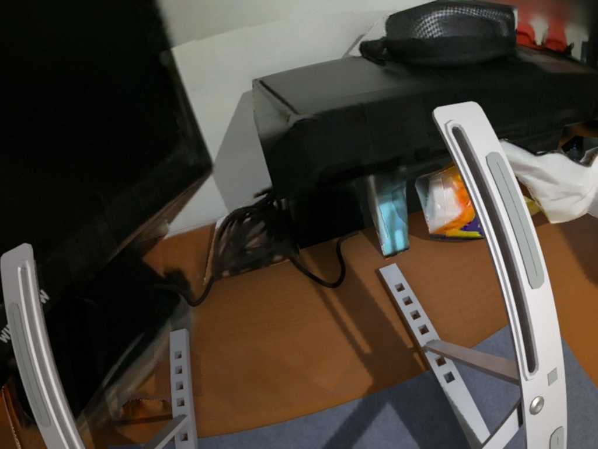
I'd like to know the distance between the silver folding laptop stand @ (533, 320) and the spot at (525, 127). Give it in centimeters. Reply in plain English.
Approximately 19.6 cm.
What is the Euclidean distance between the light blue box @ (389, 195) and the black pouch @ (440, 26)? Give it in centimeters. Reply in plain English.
approx 14.0 cm
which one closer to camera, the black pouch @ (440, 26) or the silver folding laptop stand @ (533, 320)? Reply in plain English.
The nearer one is the silver folding laptop stand.
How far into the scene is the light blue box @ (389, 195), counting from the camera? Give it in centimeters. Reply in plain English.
The depth is 23.1 cm.
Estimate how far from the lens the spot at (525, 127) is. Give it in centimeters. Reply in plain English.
Close to 18.9 cm.
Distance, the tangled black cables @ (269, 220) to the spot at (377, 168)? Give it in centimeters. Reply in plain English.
Looks like 10.7 cm.
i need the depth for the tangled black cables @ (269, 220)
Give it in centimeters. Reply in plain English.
About 25.4 cm.
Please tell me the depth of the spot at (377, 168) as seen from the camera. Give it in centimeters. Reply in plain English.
I'd say 18.4 cm.
